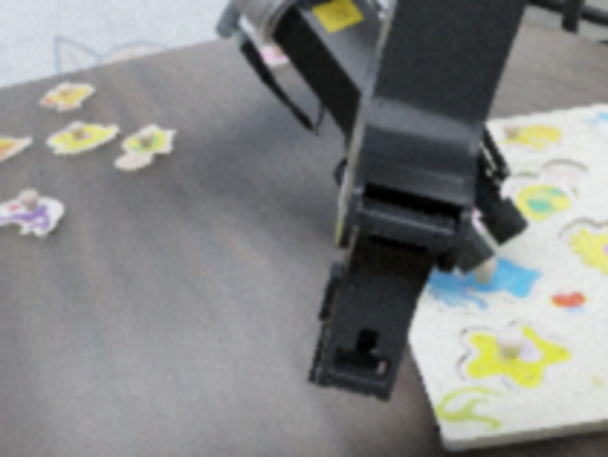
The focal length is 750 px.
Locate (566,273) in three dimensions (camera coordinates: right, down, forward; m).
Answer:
(0.130, 0.023, 0.369)

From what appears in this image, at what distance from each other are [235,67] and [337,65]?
402 millimetres

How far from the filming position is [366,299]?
0.552 feet

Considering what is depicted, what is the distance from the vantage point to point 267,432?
0.30 meters

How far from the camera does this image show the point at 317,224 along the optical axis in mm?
454

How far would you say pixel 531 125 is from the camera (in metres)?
0.53

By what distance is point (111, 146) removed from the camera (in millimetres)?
602

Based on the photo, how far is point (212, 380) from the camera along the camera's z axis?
339mm

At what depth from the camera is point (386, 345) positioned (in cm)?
17.0

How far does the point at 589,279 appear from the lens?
0.36 metres

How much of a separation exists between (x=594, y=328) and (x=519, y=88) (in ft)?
1.05

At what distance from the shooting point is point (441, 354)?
1.069ft

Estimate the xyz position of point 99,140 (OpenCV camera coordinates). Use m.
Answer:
(-0.161, -0.068, 0.606)

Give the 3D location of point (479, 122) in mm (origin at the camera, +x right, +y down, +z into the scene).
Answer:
(37, -22, 161)
